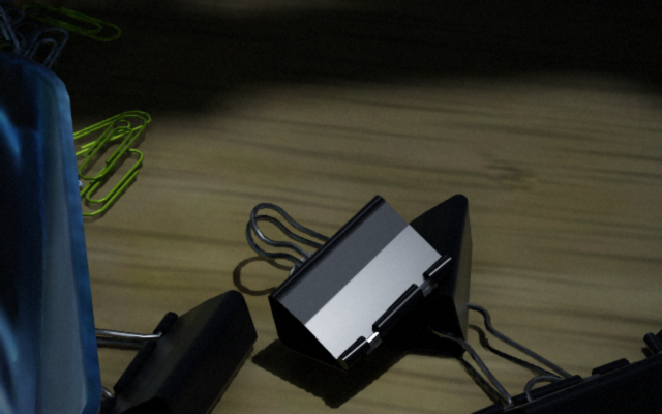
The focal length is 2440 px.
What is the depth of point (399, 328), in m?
0.553
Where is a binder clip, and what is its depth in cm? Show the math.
Pixel: (341, 321)
Edge pixels: (290, 350), (412, 228)
Size in the image = sqrt((412 - 290)**2 + (350 - 228)**2) = 173 px
Physical size ~ 3.8 cm
Distance from the camera = focal length * physical size / size in the image = 2440 * 3.8 / 173 = 53.6 cm
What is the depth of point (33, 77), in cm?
46.3
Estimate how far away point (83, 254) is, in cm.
41.1
